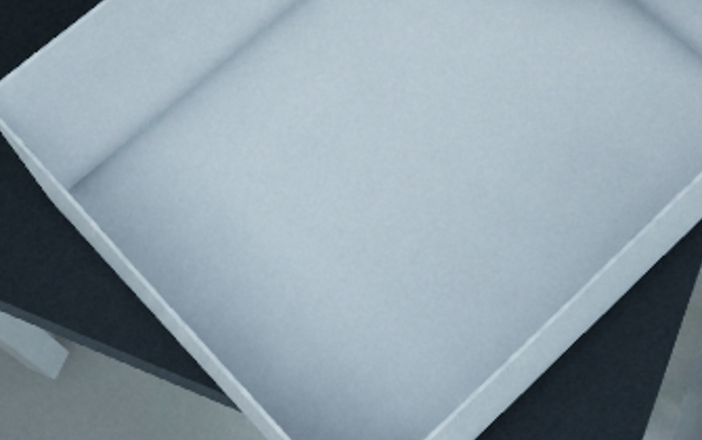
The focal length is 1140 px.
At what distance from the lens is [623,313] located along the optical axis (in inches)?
26.81

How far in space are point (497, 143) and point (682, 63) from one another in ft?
0.432

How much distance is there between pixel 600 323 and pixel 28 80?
1.166ft

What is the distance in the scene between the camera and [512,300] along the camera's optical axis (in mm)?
683

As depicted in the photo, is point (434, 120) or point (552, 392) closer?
point (552, 392)

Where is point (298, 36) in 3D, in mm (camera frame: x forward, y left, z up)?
(752, 35, 121)

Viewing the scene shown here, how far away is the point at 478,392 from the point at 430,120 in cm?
24.7

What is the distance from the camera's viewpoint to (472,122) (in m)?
0.725

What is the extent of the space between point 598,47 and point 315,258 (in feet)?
0.758

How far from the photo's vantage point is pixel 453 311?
2.239 ft

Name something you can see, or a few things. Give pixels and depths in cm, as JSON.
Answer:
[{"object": "white open box", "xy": [466, 133], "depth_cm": 72.2}]

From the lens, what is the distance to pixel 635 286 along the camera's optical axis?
68.6 centimetres

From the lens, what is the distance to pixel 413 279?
2.265 feet

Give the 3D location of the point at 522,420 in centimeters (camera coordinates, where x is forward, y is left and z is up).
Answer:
(66.2, -9.9, -11.6)

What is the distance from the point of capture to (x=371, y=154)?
0.720 metres

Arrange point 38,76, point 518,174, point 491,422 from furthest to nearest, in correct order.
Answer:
point 518,174 > point 491,422 > point 38,76

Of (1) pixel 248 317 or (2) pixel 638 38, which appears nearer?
(1) pixel 248 317

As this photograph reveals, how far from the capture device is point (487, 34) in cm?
74.6
